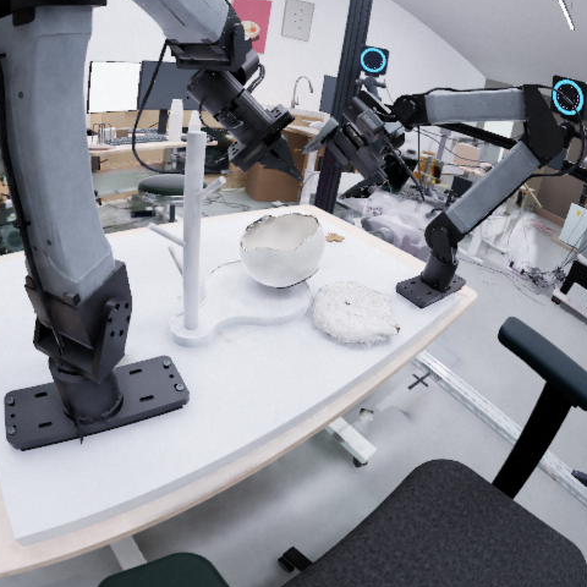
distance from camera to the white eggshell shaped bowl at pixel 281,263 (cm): 47
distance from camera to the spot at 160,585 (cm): 14
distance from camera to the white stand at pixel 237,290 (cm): 52
